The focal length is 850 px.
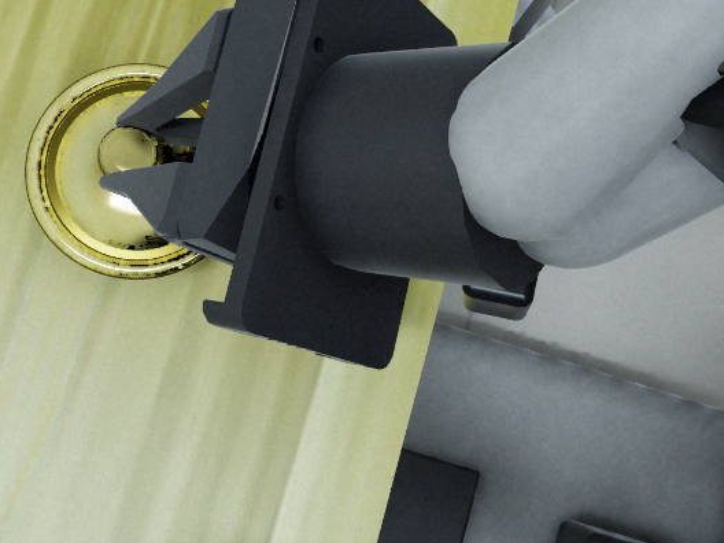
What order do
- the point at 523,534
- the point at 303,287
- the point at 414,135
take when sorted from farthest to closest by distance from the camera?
the point at 523,534, the point at 303,287, the point at 414,135

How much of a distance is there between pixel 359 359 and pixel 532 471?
702 mm

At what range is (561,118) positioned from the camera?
0.16m

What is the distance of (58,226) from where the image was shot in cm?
29.1

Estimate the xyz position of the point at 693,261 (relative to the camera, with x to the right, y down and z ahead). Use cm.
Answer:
(43.9, -1.5, 115.0)

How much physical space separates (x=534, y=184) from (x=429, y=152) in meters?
0.02

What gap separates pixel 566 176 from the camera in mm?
164

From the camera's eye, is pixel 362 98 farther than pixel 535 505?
No

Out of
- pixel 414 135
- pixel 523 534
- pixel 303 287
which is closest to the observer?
pixel 414 135

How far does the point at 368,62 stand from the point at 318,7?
0.059ft

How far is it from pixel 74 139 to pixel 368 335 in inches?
5.33

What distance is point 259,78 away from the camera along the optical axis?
208 millimetres

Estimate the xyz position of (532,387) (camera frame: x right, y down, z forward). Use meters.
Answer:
(0.176, 0.120, 0.897)

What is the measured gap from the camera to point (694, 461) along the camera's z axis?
0.91 m

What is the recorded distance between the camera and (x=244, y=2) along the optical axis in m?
0.21

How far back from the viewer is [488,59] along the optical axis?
0.596 feet

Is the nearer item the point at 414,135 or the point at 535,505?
the point at 414,135

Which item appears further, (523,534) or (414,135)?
(523,534)

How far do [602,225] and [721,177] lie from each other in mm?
27

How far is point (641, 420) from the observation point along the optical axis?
90.7cm

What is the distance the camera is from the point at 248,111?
209mm

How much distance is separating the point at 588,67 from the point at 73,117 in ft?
0.67

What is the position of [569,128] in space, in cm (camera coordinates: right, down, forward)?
(3.8, -2.7, 15.9)
